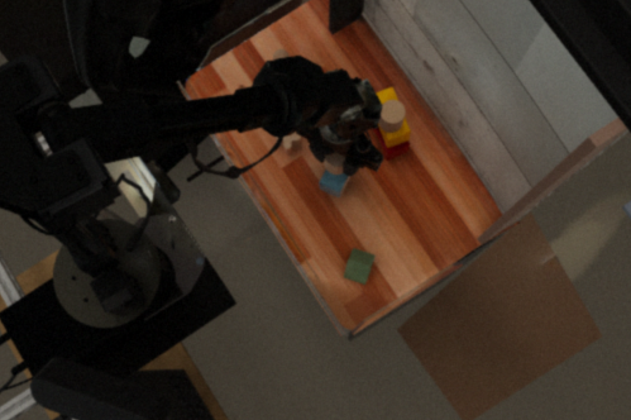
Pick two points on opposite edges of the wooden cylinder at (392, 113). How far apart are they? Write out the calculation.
Physical size ≈ 3.7 cm
Edges: (389, 132), (395, 100)
Apparent size = √((395 − 389)² + (132 − 100)²) = 33 px
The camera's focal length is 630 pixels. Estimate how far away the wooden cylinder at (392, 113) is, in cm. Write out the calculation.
Distance from the camera = focal length × physical size / apparent size = 630 × 3.7 / 33 = 70.6 cm
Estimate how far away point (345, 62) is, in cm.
81.7
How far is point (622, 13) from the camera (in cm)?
39.6
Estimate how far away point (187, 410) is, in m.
0.998
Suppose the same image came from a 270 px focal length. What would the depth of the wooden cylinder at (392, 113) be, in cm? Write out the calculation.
Distance from the camera = focal length × physical size / apparent size = 270 × 3.7 / 33 = 30.3 cm
